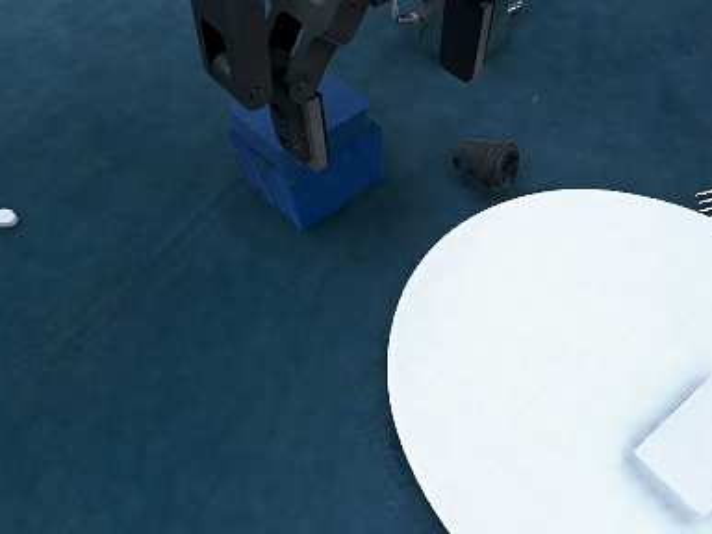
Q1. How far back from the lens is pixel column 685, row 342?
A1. Around 23.4 cm.

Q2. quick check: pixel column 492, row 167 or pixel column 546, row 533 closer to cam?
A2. Looks like pixel column 546, row 533.

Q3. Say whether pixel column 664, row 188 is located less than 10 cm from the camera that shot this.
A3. Nope.

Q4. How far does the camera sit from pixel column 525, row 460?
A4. 20.9 cm from the camera.

